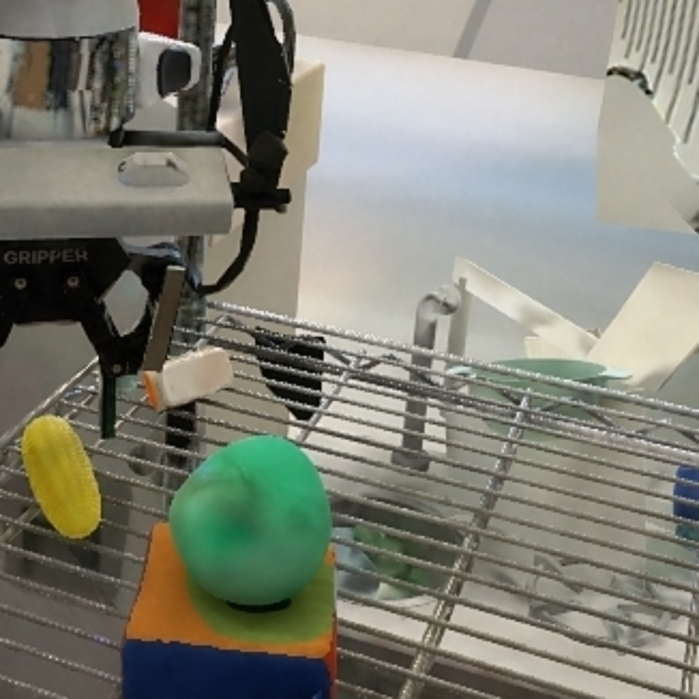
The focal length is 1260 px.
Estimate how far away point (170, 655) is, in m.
0.462
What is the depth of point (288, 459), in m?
0.468
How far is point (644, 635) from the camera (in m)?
0.990
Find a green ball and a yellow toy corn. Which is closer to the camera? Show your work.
Green ball: at (279, 539), depth: about 45.5 cm
Yellow toy corn: at (54, 470), depth: about 65.1 cm
Depths: 45.5 < 65.1
Answer: green ball
